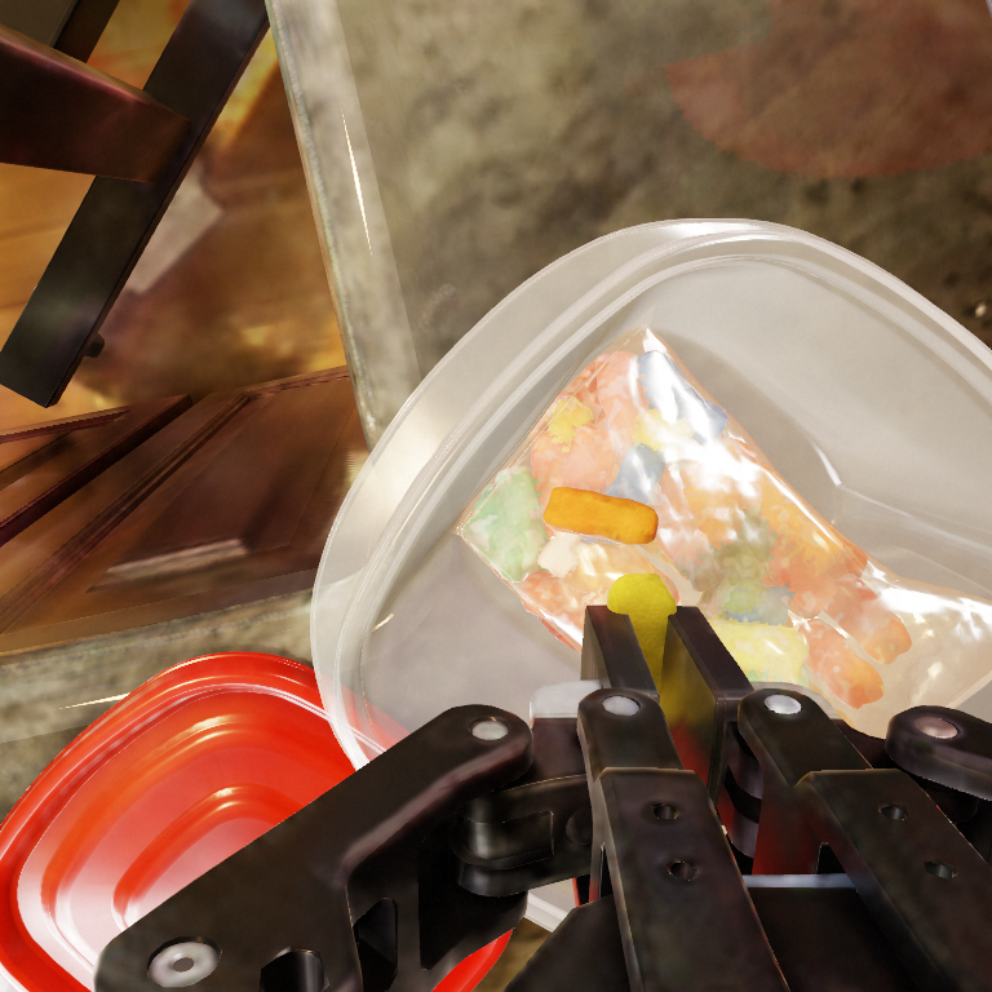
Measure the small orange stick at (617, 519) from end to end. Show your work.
Real span ~ 3.0 cm
Edge pixels: (546, 505), (657, 527)
Span in the image = sqrt((657 - 546)**2 + (527 - 505)**2) = 113 px
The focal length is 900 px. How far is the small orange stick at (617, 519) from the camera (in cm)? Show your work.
Distance from the camera = focal length * real span / span in the image = 900 * 3.0 / 113 = 23.9 cm
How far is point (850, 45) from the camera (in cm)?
24.2
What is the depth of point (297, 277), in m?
1.13
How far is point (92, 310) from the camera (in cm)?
100.1
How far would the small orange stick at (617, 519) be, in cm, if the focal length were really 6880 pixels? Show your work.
Distance from the camera = focal length * real span / span in the image = 6880 * 3.0 / 113 = 182.7 cm
